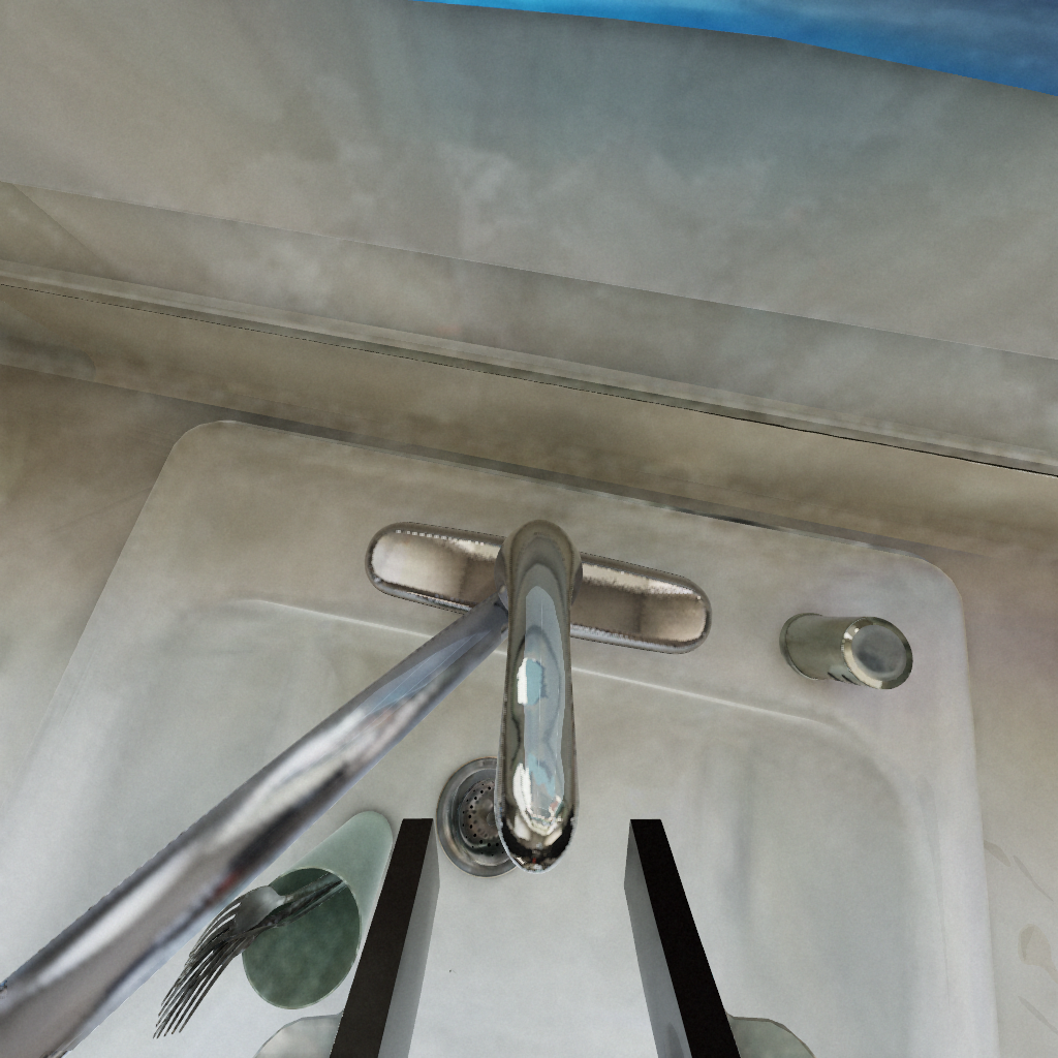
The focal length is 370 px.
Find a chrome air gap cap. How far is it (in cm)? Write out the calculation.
Pixel: (859, 645)
Edge pixels: (841, 681), (850, 616)
Size in pixels = √((850 − 841)² + (681 − 616)²) = 66 px
Real size ≈ 4.1 cm
Distance from the camera = focal length × real size / size in pixels = 370 × 4.1 / 66 = 23.0 cm
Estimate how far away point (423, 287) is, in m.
0.20
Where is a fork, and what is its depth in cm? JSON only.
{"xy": [267, 897], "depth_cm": 28.7}
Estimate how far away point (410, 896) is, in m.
0.07
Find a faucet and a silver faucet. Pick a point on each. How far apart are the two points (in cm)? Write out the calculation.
Faucet: at (160, 896), depth ≈ 11.7 cm
Silver faucet: at (650, 595), depth ≈ 26.2 cm
Difference in the image plane ≈ 21.1 cm
Depth difference = 26.2 − 11.7 = 14.5 cm
Straight-line distance = √(difference in the image plane² + depth difference²) = √(21.1² + 14.5²) = 25.6 cm
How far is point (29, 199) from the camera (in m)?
0.20
